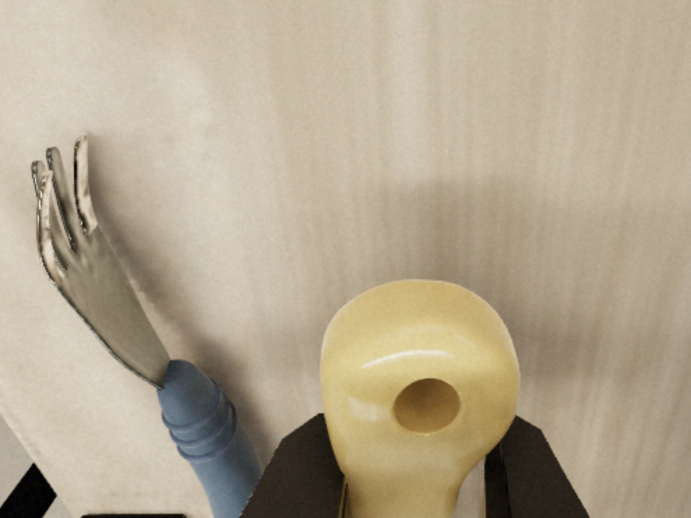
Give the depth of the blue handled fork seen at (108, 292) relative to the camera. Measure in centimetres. About 11.3 centimetres
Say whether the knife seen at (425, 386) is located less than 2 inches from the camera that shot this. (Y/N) N
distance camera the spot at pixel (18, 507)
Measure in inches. About 7.4 inches
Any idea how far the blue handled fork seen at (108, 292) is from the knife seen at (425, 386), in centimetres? About 6.9 centimetres
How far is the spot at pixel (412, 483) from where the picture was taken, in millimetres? About 78 millimetres
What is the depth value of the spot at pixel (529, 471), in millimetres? About 74 millimetres
